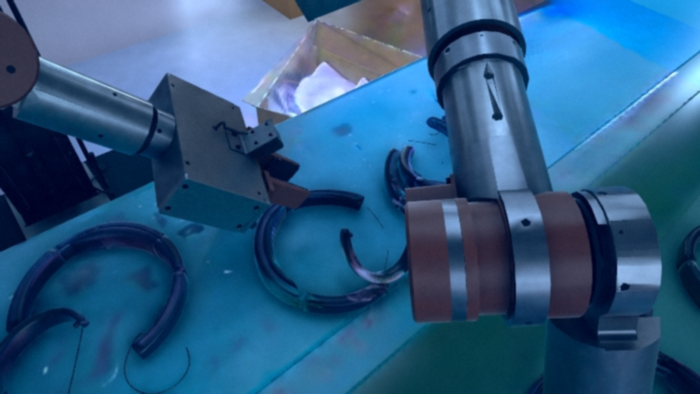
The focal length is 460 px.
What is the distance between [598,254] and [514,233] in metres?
0.034

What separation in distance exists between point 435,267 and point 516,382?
32.4 cm

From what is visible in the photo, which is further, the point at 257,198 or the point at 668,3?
the point at 668,3

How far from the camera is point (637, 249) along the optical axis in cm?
17.7

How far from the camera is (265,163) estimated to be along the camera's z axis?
498 millimetres

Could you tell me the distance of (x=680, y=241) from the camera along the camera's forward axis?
1.896ft

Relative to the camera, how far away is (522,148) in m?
0.216

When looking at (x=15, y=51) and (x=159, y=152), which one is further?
(x=159, y=152)

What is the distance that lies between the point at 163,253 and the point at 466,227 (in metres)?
0.384

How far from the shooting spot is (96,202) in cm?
100.7

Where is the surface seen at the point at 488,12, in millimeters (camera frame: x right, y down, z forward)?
(78, -104, 259)

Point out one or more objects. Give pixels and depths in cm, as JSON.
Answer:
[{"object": "black headband", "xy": [97, 237], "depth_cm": 49.4}]

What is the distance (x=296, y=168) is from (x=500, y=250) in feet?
1.165

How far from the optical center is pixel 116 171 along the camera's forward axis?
109.2 centimetres

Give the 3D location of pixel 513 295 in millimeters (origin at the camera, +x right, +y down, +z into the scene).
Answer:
(66, 40, 187)

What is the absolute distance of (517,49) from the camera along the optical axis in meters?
0.255

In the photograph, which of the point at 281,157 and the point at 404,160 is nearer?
the point at 281,157

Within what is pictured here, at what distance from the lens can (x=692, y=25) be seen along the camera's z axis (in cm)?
95.9
